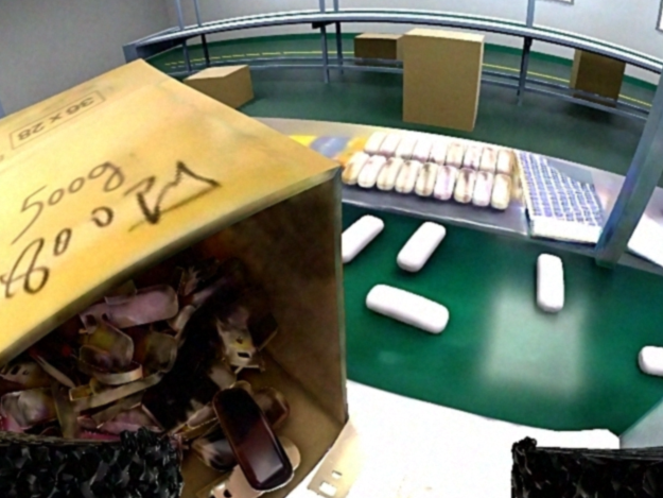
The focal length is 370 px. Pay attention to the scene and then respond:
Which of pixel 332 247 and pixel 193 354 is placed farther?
pixel 193 354

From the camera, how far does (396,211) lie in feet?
1.916

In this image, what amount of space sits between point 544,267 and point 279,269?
1.173 feet

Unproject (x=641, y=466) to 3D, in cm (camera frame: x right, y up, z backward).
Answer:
(3.9, -2.8, -3.0)

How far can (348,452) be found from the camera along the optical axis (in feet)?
0.960

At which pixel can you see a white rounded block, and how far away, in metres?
(416, 316), 0.402 metres

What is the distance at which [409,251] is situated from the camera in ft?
1.585

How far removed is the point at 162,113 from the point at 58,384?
0.311m

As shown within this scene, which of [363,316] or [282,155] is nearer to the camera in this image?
[282,155]

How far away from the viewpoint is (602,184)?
2.017 ft

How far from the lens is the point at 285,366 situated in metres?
0.374

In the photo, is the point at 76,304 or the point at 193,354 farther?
the point at 193,354

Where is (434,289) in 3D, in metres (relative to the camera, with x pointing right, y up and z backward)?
(0.130, -0.051, -0.456)

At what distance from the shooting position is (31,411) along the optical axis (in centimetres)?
26.9

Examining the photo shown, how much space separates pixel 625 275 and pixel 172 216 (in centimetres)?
58.4

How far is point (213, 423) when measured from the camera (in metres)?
0.316

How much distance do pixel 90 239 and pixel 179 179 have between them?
4.3 cm

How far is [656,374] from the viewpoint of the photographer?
30.1 centimetres
